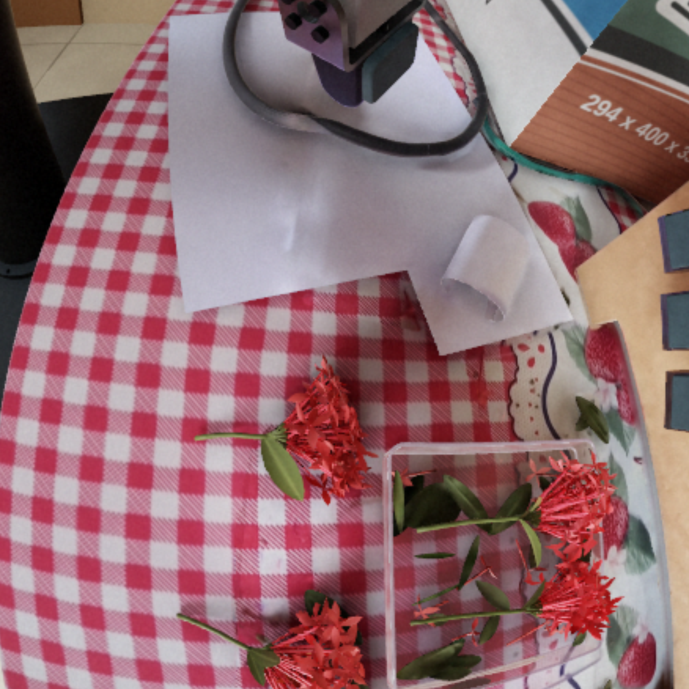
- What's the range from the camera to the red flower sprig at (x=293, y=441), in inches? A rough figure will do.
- Somewhere near 7 in.
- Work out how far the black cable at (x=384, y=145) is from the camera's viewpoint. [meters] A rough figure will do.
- 0.23 m.
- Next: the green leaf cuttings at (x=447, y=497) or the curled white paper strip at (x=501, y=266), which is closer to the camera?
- The green leaf cuttings is closest.
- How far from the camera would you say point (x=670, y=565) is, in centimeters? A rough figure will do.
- 17 cm or so.
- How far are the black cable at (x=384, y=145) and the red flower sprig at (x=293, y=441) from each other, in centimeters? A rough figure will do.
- They're about 17 cm apart.
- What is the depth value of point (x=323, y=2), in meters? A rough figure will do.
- Roughly 0.07 m.
